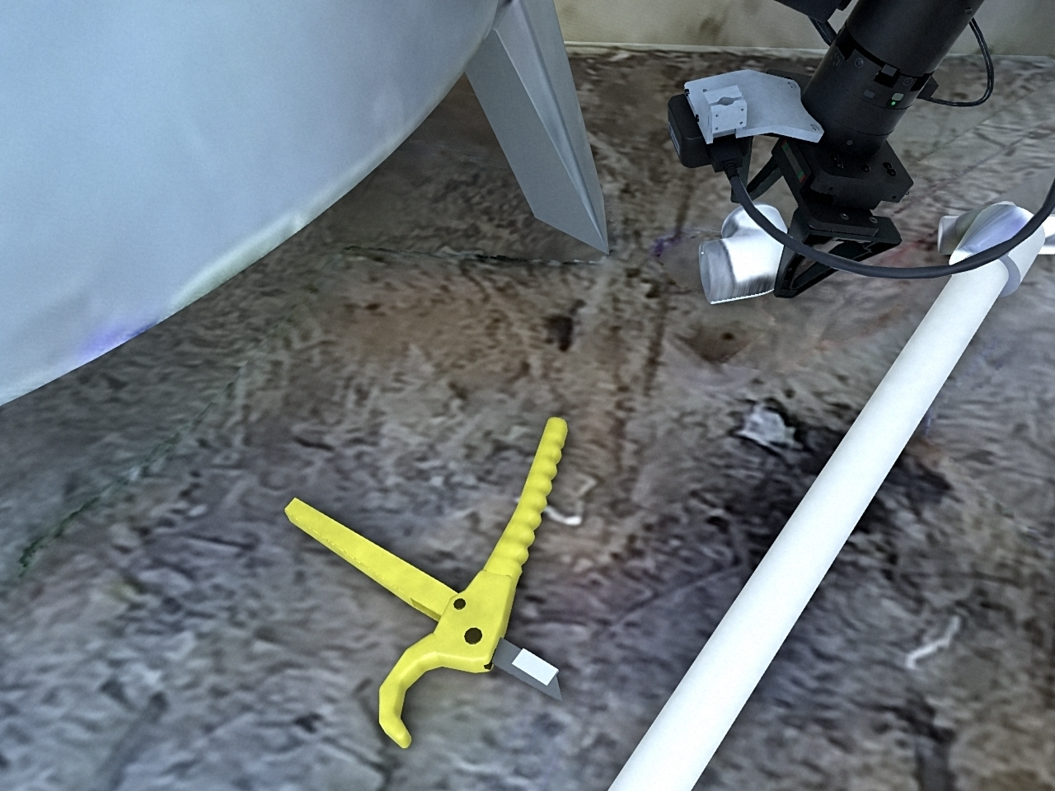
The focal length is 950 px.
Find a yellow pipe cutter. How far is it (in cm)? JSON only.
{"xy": [460, 630], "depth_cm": 49.2}
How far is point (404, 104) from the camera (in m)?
0.460
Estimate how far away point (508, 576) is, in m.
0.511
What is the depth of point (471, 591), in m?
0.507
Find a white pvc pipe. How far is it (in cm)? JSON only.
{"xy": [759, 618], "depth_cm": 45.0}
